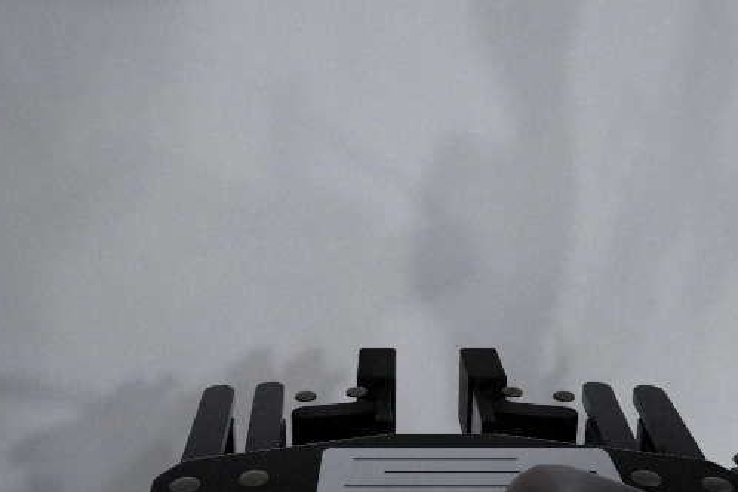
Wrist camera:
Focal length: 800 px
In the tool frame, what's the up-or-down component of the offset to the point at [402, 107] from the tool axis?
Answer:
Up: 5.8cm
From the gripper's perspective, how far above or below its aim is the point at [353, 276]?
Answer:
Up: 0.6cm
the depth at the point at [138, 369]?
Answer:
Roughly 20.2cm
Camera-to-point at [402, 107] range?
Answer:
Roughly 25.5cm
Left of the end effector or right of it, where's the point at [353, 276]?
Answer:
Left
